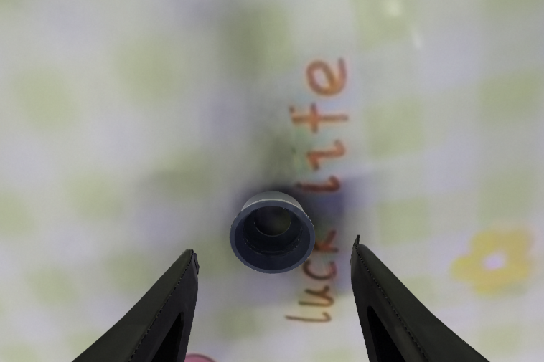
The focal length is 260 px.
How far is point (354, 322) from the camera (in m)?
0.145
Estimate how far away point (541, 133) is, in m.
0.109
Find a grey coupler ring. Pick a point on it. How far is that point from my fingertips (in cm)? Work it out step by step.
Where the fingertips would meet: at (274, 257), depth: about 9.9 cm
Grey coupler ring: at (301, 234), depth: about 11.7 cm
Forward = object depth - fingertip depth = 11.7 - 9.9 = 1.8 cm
Right of the fingertips: about 1.3 cm
Down from the fingertips: about -0.3 cm
Straight-line distance = sqrt(forward^2 + right^2 + down^2) = sqrt(1.8^2 + 1.3^2 + (-0.3)^2) = 2.2 cm
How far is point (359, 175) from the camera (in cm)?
11.7
